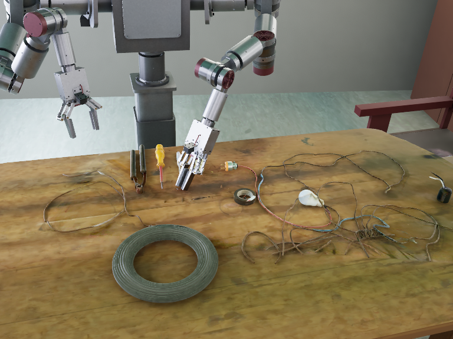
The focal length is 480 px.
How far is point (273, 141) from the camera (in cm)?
176.4
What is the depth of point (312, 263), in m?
1.246
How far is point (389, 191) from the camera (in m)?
1.532
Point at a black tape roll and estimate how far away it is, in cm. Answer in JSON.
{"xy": [236, 193], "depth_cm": 145.8}
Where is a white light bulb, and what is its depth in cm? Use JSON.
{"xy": [305, 196], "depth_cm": 142.5}
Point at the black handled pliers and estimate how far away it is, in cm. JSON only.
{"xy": [141, 153], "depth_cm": 162.4}
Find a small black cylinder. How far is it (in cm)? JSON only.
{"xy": [444, 195], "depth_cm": 147.6}
